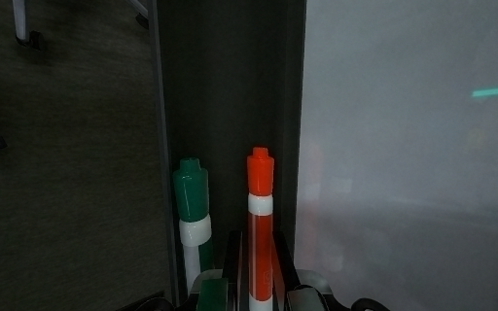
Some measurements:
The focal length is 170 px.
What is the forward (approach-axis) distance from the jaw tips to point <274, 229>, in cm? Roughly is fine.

About 2 cm

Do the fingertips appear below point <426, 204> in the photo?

Yes

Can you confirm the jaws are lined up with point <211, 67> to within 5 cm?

No

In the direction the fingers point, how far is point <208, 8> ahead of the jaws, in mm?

About 6 mm

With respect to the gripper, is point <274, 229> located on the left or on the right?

Right

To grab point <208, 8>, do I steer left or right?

Left

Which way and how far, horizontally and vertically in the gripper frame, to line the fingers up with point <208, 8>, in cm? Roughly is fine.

Left by 3 cm; up by 13 cm

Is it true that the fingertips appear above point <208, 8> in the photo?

No

